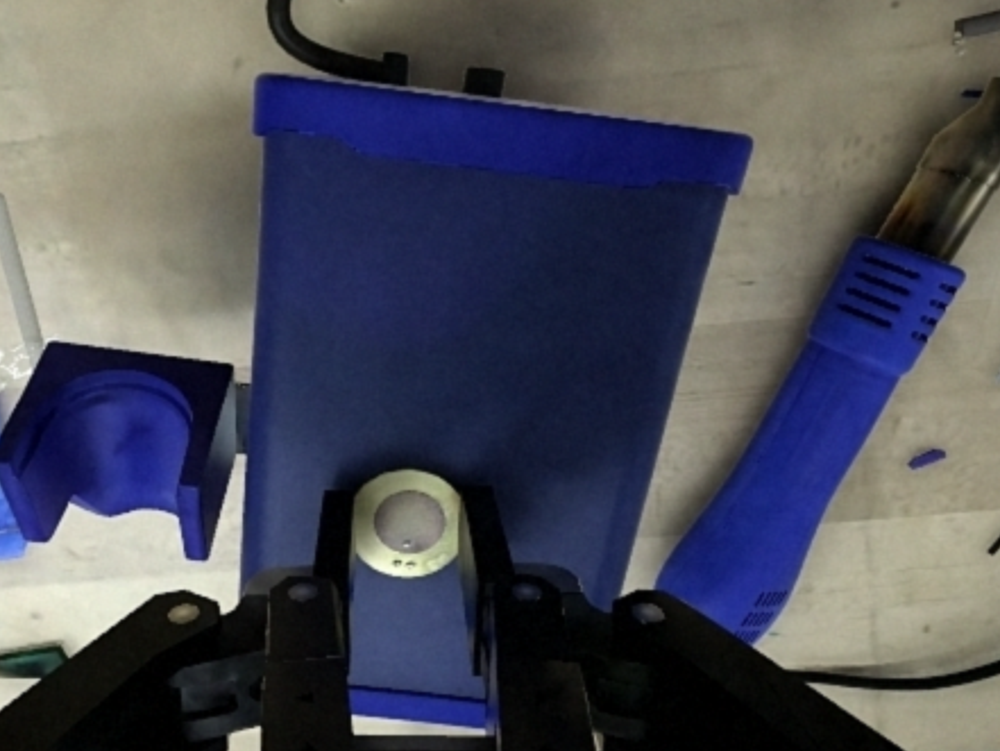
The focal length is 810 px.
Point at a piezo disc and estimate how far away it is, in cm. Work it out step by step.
Position in the image: (418, 511)
Endpoints: (356, 522), (458, 522)
Size in pixels = 458 − 356 = 102 px
Actual size ≈ 2.3 cm
Distance from the camera = focal length × actual size / size in pixels = 810 × 2.3 / 102 = 18.3 cm
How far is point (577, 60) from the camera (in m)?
0.28
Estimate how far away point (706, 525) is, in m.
0.32
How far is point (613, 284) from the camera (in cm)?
16.2
